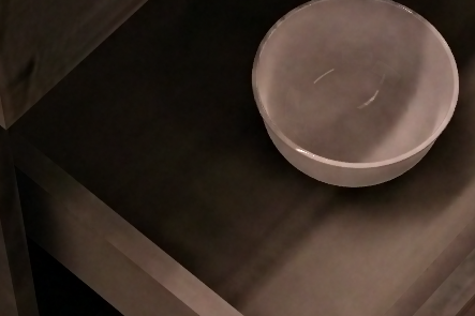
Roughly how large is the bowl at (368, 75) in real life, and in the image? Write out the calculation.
Physical size ≈ 12.8 cm
Opposite edges: (283, 156), (422, 17)
Size in the image = √((422 − 283)² + (156 − 17)²) = 197 px
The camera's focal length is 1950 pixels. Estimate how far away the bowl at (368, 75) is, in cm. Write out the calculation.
Distance = focal length × physical size ÷ size in the image = 1950 × 12.8 ÷ 197 = 126.7 cm
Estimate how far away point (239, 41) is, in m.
1.299
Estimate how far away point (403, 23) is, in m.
1.234
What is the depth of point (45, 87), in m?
1.022
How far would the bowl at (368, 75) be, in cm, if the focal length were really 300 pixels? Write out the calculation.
Distance = focal length × physical size ÷ size in the image = 300 × 12.8 ÷ 197 = 19.5 cm
